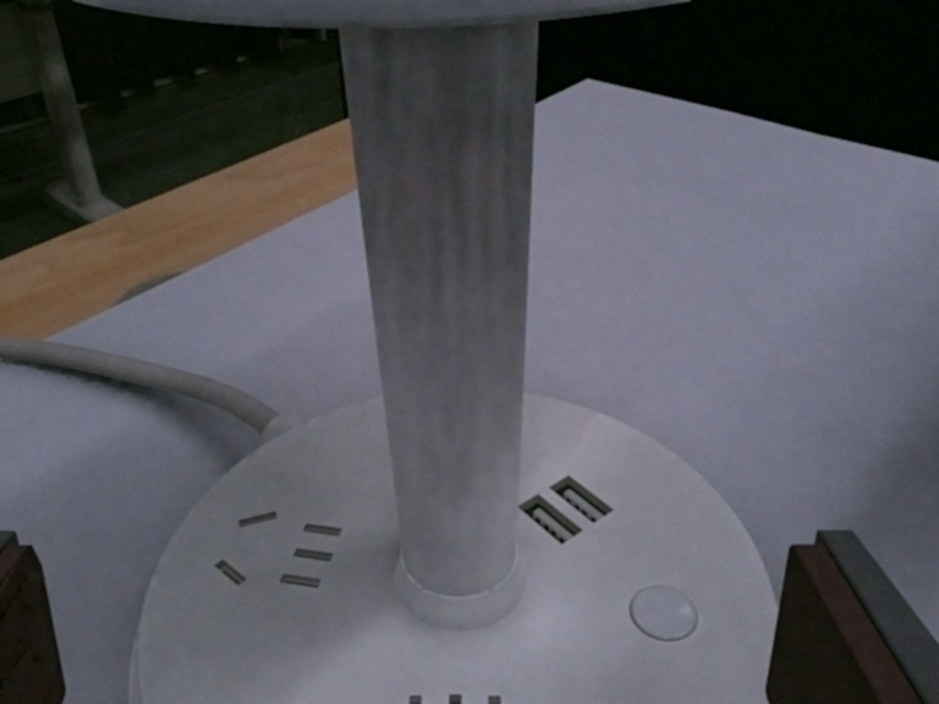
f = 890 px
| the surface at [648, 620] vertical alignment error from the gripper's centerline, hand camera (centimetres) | down: 4.3 |
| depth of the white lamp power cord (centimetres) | 22.2 |
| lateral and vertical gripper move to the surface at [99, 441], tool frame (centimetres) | left: 9.4, then down: 5.6 |
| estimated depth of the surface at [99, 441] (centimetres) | 24.0 |
